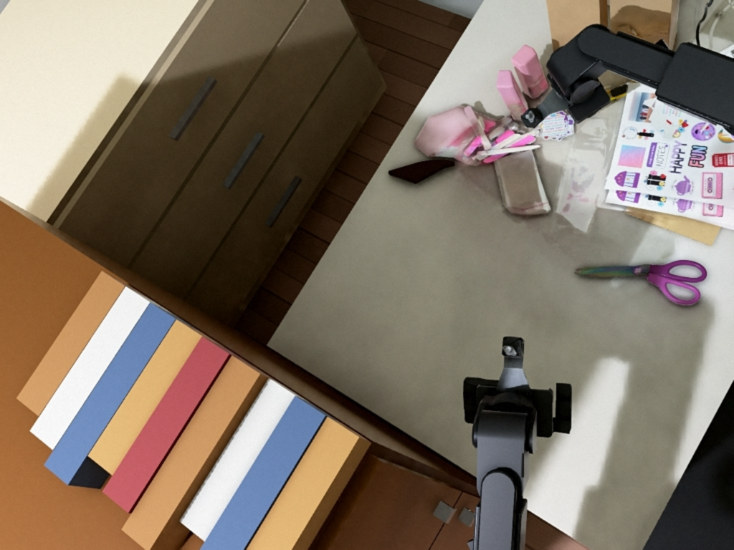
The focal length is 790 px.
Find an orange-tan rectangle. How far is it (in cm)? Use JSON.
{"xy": [88, 312], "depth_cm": 98.9}
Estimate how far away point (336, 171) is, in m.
2.378
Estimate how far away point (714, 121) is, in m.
1.086
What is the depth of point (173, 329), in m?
0.945
